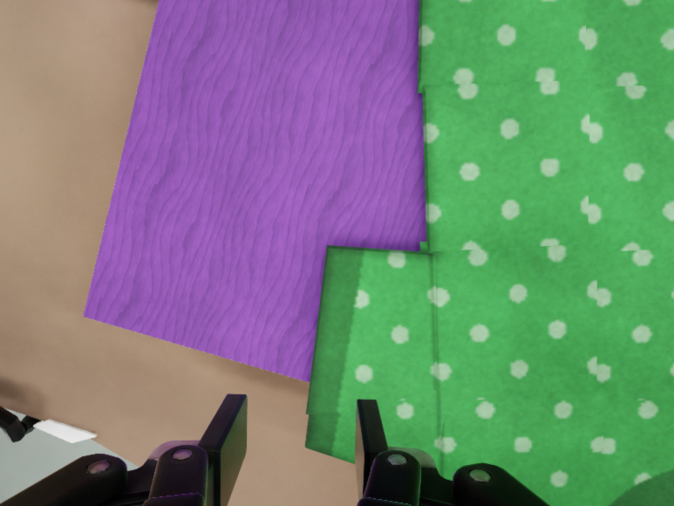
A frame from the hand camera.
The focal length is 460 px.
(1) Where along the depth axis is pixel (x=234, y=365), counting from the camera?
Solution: About 0.314 meters
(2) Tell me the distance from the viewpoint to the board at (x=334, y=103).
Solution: About 0.210 meters
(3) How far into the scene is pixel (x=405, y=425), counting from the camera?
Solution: About 0.221 meters
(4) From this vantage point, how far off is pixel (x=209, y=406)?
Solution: About 0.317 meters
